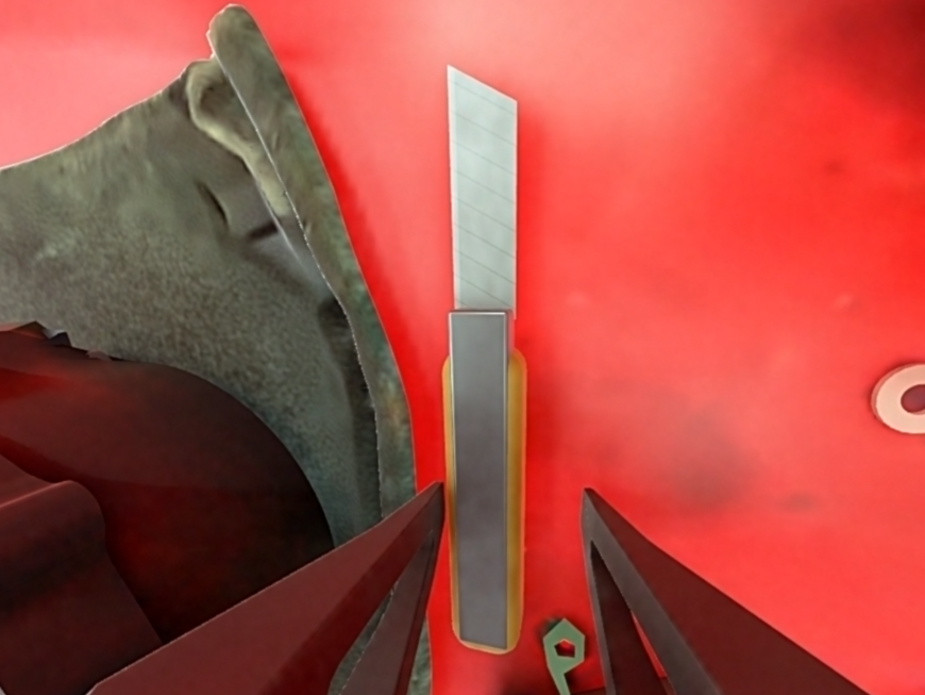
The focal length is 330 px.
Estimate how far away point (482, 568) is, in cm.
10.4
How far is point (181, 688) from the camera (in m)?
0.035
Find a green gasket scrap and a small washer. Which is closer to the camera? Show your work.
Green gasket scrap: pixel (552, 638), depth ≈ 12.0 cm
Small washer: pixel (893, 385), depth ≈ 8.4 cm
Depths: 8.4 < 12.0
Closer: small washer
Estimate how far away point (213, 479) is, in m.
0.089
